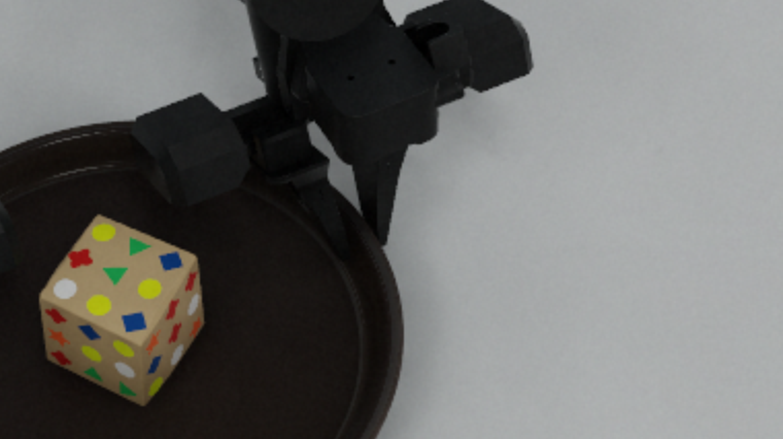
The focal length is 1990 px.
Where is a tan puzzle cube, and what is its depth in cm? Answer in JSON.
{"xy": [139, 306], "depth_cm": 91.4}
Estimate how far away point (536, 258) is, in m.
0.99
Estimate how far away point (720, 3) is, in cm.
108.3
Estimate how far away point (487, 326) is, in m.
0.97
